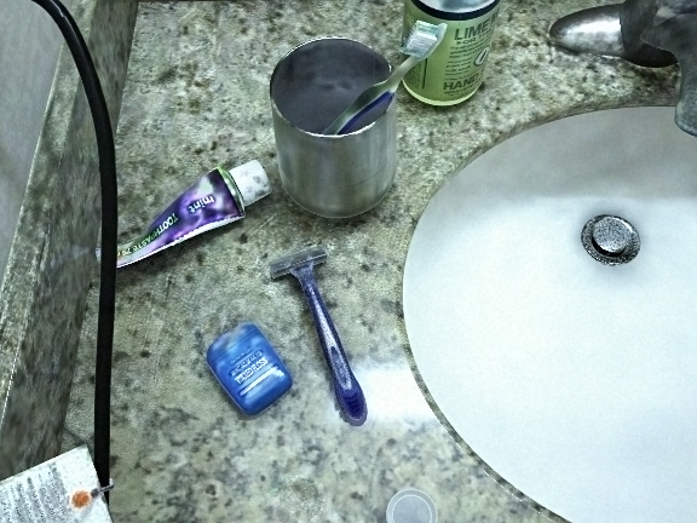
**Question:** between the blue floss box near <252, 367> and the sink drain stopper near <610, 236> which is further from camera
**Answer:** sink drain stopper

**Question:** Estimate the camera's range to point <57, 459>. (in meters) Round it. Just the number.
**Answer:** 0.34

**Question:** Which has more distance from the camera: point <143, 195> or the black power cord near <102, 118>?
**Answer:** point <143, 195>

